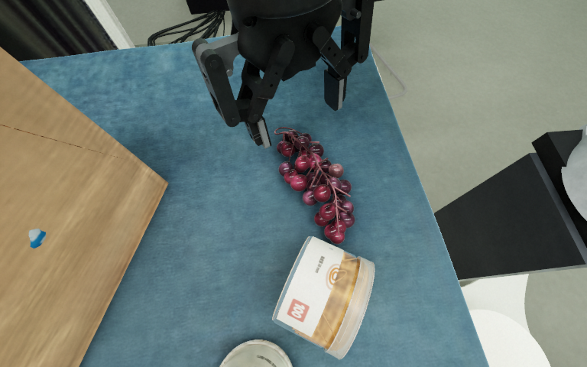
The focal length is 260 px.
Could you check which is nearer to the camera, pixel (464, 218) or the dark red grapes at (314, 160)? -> The dark red grapes at (314, 160)
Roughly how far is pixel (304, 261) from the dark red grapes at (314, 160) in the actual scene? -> 12.6 cm
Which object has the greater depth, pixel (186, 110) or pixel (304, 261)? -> Pixel (186, 110)
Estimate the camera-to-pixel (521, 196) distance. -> 35.8 cm
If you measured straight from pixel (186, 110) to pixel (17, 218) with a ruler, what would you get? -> 24.3 cm
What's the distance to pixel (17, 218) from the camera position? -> 16.9 cm
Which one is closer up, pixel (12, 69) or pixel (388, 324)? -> Pixel (12, 69)
